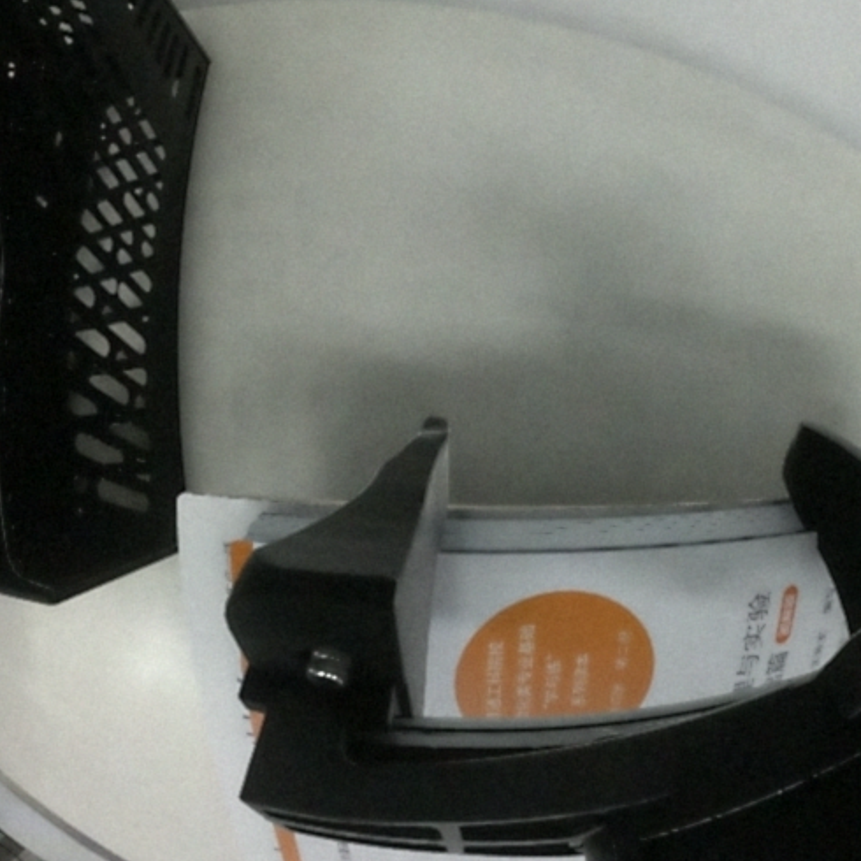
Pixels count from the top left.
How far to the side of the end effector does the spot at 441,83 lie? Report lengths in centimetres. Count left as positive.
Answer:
+6.2
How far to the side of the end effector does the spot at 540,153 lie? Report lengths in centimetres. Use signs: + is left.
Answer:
+1.7
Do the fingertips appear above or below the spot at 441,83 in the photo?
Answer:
Below
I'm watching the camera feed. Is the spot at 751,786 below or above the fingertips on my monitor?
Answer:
Below
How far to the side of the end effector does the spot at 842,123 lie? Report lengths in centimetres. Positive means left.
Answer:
-16.5
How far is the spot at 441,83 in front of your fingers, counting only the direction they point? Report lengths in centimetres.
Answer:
13.8
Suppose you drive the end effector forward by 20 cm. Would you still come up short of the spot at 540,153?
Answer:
Nope
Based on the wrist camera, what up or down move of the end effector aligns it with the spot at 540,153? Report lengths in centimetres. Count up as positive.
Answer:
+7.5
